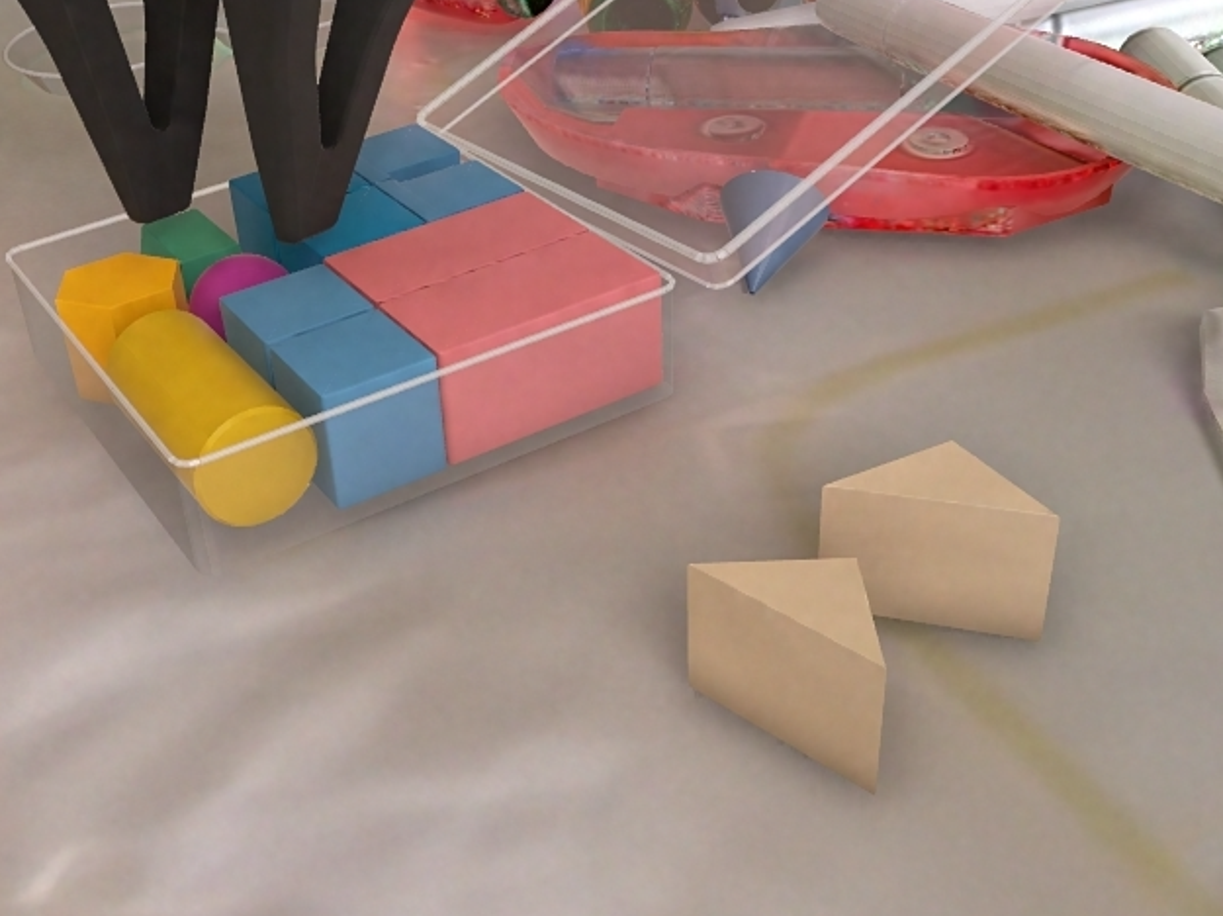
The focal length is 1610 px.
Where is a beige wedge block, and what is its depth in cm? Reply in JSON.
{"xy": [977, 539], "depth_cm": 20.1}
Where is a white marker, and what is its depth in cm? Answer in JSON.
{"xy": [1198, 132], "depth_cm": 26.6}
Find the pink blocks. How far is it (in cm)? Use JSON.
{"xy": [521, 235], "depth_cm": 26.6}
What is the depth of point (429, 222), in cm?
27.5
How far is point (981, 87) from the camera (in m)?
0.301
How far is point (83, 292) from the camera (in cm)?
26.7
